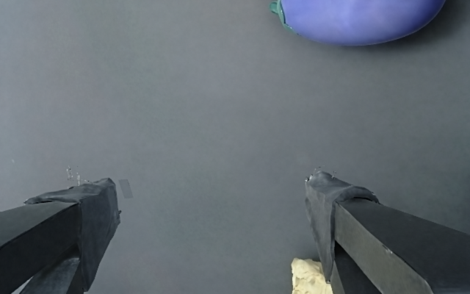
how far ahead of the gripper tips is pixel [399, 62] along its axis
Roughly is fine. approximately 9 cm
how far ahead of the gripper tips is pixel [252, 234] along its axis
Roughly is fine. approximately 12 cm
how far ahead of the gripper tips is pixel [463, 132] along its axis
Roughly is fine. approximately 7 cm
how much do we shift the wrist sideways to center the fingers on pixel [463, 132]
Roughly is fine. right by 10 cm
left/right distance from the fingertips to pixel [399, 62]
Roughly is fine. right by 8 cm
Please state the horizontal and vertical adjustment that aligns the gripper's axis with pixel [252, 234]. Roughly is fine. right by 2 cm; down by 11 cm
